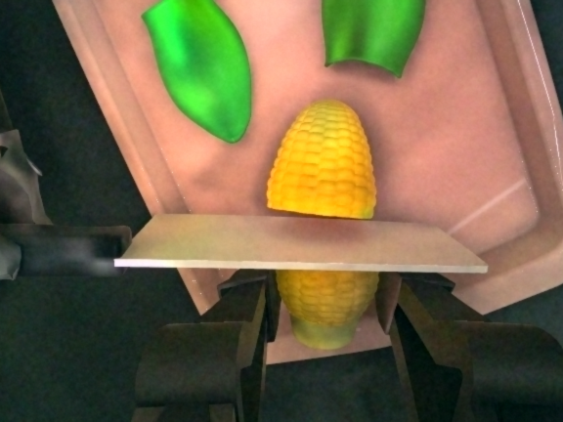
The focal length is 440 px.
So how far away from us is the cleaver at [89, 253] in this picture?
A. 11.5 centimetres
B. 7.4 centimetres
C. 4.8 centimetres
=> A
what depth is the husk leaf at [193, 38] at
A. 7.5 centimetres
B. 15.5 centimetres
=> B
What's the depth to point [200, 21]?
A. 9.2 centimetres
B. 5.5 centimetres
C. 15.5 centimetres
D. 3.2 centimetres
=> C
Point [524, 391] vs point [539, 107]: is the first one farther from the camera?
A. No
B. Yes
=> A
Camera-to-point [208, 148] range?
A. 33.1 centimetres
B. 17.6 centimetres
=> B
